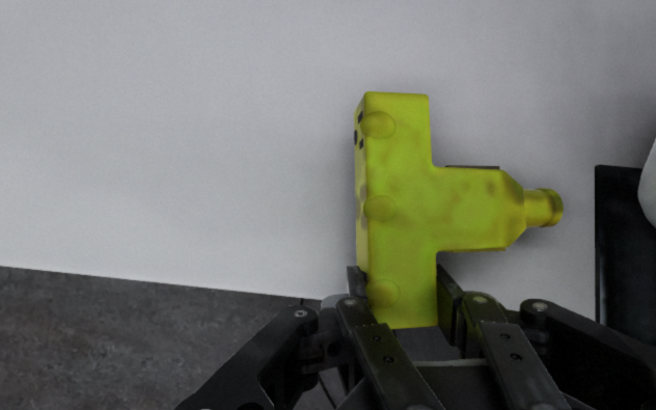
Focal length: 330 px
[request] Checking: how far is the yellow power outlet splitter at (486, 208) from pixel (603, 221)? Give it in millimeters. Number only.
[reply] 82
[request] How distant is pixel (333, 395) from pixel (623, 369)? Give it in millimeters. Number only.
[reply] 949
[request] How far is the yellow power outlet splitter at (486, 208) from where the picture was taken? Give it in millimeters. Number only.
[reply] 155
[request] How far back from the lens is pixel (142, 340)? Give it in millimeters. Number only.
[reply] 933
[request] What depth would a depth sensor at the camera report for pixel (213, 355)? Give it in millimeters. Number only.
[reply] 925
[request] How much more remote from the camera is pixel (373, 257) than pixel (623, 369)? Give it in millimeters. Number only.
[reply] 54
